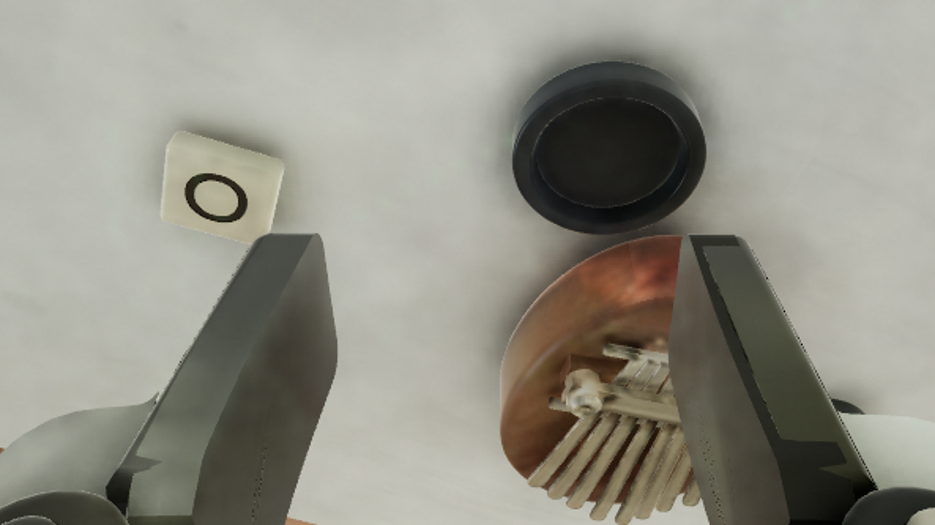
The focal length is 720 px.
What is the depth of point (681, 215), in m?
0.133
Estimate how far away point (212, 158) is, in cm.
12.0
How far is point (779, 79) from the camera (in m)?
0.114
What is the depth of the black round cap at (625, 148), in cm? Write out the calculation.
True size ≈ 3.1 cm
Opposite edges: (512, 148), (705, 148)
Size in pixels = 705 - 512 = 193 px
Depth = focal length * true size / size in pixels = 720 * 3.1 / 193 = 11.6 cm
